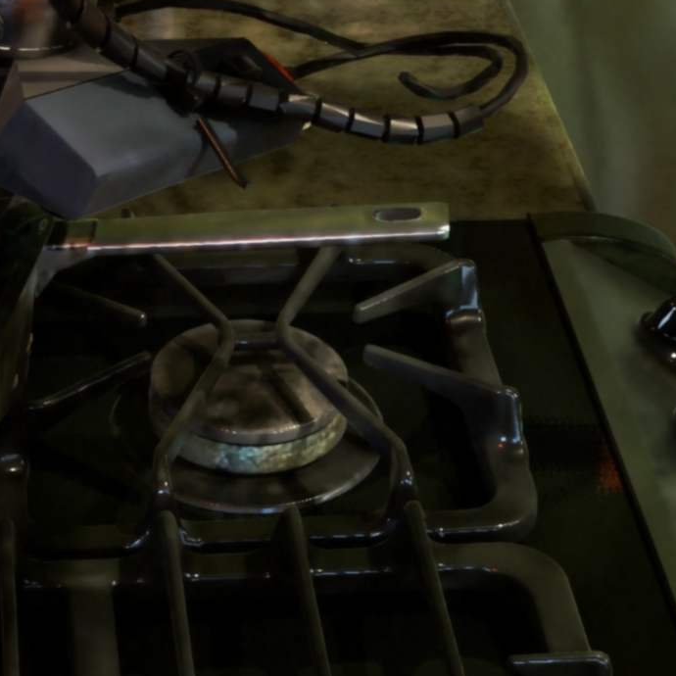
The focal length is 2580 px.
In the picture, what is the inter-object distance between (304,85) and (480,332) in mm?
299

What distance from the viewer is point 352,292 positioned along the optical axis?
4.188 feet

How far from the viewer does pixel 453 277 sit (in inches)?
47.34

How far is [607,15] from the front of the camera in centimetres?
164.1

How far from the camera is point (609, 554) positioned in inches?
43.98

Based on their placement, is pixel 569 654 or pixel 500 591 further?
pixel 500 591

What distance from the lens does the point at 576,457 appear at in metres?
1.174

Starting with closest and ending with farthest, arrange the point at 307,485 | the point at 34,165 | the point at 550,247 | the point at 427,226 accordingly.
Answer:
the point at 34,165
the point at 427,226
the point at 307,485
the point at 550,247

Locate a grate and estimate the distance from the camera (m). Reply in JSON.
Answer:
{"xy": [435, 564], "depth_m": 1.063}

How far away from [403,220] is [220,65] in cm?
19.6

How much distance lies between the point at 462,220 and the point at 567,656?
404mm

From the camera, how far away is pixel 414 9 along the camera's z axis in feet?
5.061

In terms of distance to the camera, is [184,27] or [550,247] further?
[184,27]

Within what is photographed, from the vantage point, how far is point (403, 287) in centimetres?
118.3

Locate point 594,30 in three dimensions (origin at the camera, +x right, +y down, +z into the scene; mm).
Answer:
(163, -196, 1646)

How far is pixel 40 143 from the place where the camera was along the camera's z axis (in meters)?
0.792

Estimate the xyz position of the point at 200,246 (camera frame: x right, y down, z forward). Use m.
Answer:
(-0.056, -0.037, 1.049)

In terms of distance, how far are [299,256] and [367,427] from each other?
176 mm
